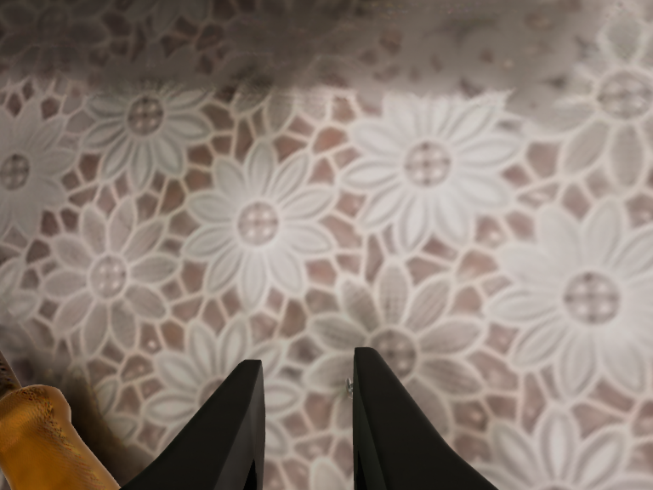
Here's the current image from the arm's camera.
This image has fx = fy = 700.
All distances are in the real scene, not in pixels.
distance from pixel (205, 445) to pixel (388, 396)? Reply in plain English.
Answer: Between pixel (205, 445) and pixel (388, 396), the distance is 22 millimeters.
distance from pixel (35, 411) to pixel (9, 458)? Reply in plain English.
Answer: Between pixel (35, 411) and pixel (9, 458), the distance is 10 millimeters.
distance from pixel (210, 445) to pixel (412, 421)? Reply in plain English.
Answer: Between pixel (210, 445) and pixel (412, 421), the distance is 22 millimeters.
Pixel (205, 445) vs pixel (35, 411): is the first one farther from the camera?
Answer: No.
